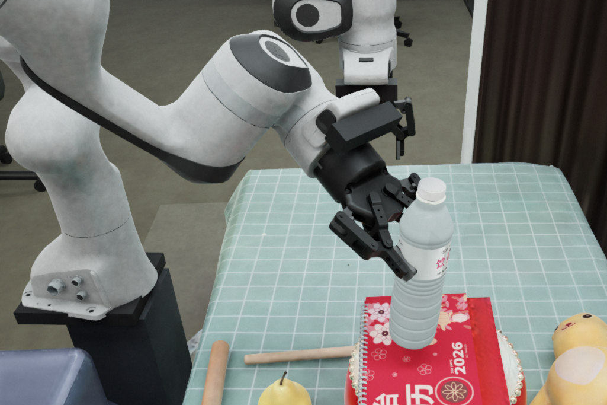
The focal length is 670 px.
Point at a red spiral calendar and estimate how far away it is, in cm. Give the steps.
Position in the image: (449, 365)
Opposite edges: (358, 359), (501, 358)
Span in pixels = sqrt((501 - 358)^2 + (359 - 358)^2) = 143 px
Physical span ≈ 18.1 cm
Depth = focal length * physical span / span in pixels = 670 * 18.1 / 143 = 84.8 cm
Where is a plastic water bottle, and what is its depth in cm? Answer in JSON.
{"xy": [423, 246], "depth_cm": 71.8}
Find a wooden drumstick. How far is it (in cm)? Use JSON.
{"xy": [261, 359], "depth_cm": 104.0}
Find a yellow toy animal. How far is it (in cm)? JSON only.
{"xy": [578, 390], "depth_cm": 88.3}
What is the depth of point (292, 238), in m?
1.327
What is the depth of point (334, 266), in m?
1.251
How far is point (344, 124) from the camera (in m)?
0.719
